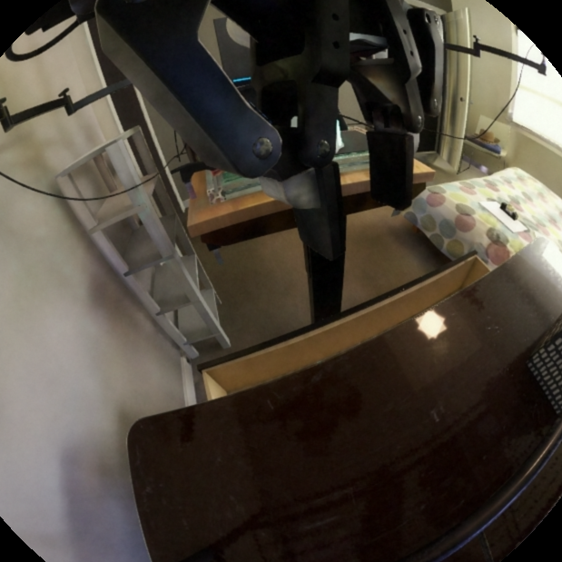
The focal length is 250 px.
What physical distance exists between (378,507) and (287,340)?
1.129 ft

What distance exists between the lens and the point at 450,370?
23.1 cm

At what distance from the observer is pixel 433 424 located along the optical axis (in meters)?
0.20

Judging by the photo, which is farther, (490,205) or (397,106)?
(490,205)

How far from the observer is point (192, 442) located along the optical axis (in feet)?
0.72

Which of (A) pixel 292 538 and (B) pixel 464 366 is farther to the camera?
(B) pixel 464 366

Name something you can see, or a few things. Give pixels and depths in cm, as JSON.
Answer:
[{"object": "flat white rectangular sheet", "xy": [497, 211], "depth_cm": 99.9}]

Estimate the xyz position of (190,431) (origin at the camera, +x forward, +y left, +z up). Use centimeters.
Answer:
(22.8, 10.2, -17.0)

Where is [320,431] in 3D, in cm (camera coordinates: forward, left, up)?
(21.7, -4.1, -15.3)

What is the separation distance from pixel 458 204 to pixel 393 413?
1.37 m

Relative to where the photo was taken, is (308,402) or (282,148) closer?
(282,148)

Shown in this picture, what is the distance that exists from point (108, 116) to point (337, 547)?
159.6 cm

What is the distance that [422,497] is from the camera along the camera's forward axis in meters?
0.15

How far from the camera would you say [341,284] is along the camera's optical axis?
753 mm

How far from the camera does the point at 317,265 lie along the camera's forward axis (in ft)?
2.19

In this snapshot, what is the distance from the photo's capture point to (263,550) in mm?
132

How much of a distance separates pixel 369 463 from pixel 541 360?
26.0 centimetres

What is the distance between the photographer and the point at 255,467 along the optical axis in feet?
0.65
